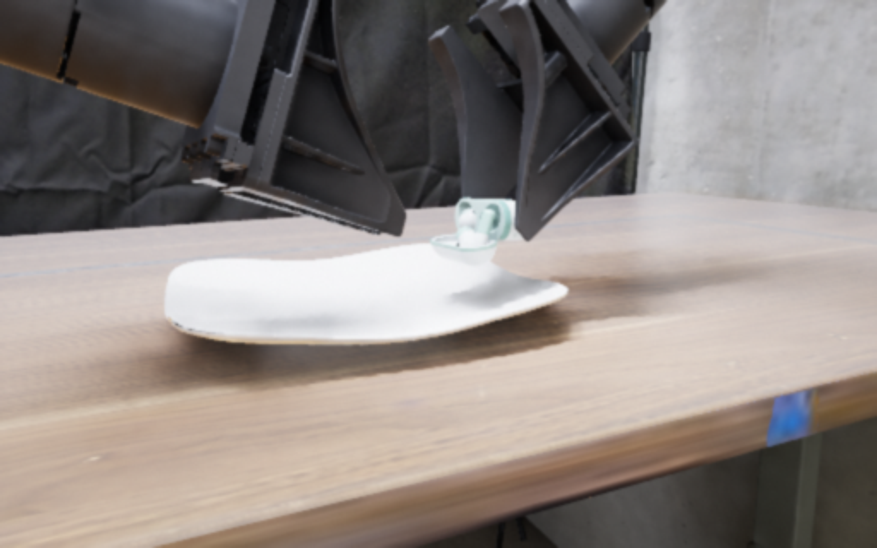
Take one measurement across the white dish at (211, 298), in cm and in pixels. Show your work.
True span ~ 22.0 cm
Opposite edges: (164, 311), (551, 282)
Apparent span = sqrt((551 - 164)**2 + (311 - 282)**2) = 388 px
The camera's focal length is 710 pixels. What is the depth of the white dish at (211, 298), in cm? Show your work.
Depth = focal length * true span / apparent span = 710 * 22.0 / 388 = 40.3 cm
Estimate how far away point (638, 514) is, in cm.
140.2
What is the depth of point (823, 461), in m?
1.01
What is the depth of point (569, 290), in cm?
49.5
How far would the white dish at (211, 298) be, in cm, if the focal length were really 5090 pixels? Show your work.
Depth = focal length * true span / apparent span = 5090 * 22.0 / 388 = 288.6 cm
